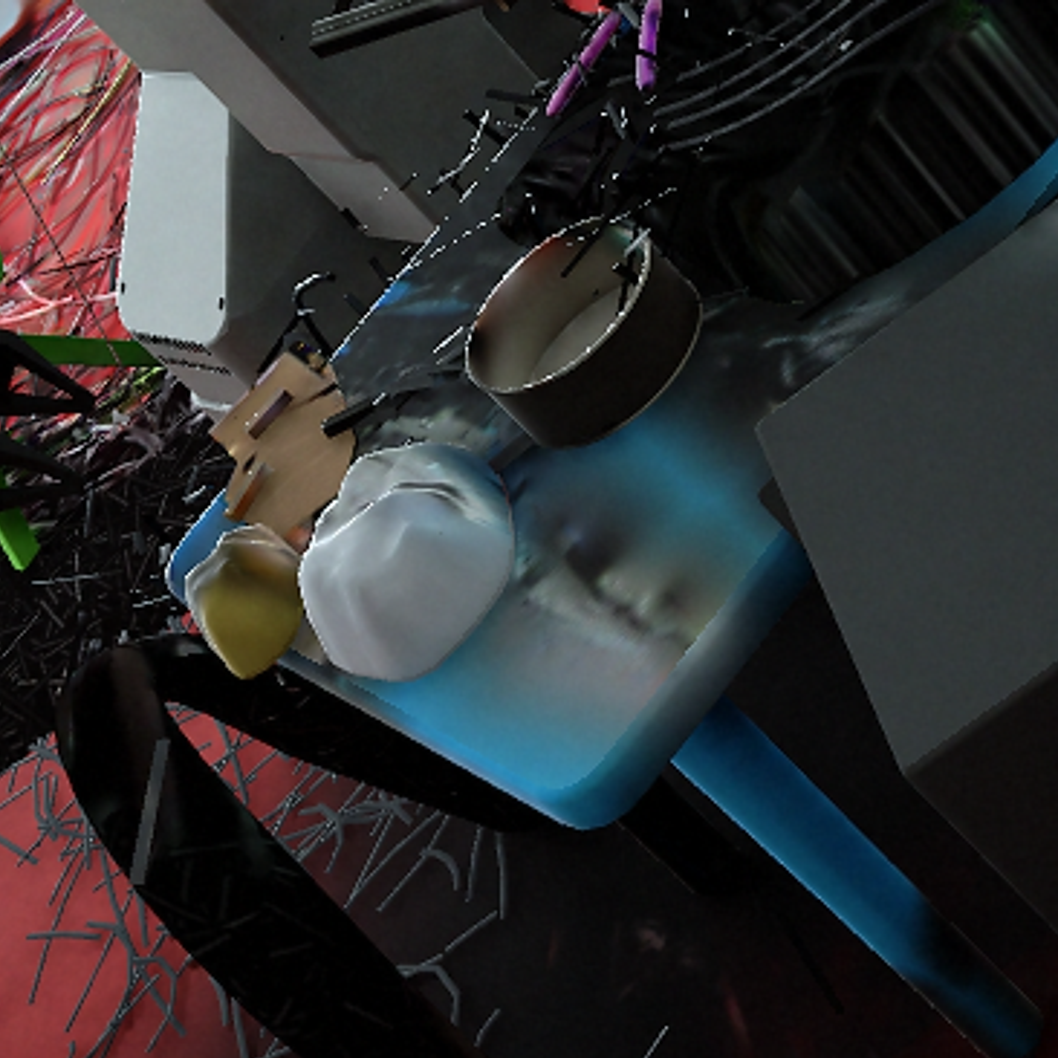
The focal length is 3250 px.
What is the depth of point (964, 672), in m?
1.503
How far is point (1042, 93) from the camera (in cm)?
204.5
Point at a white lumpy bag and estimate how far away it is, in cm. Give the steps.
Location: (429, 579)
Edges: (341, 669), (474, 451)
Size in the image = √((474 - 341)² + (669 - 451)²) = 255 px
True size ≈ 17.5 cm
Distance = focal length · true size / size in the image = 3250 · 17.5 / 255 = 223.0 cm
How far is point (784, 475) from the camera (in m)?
1.678
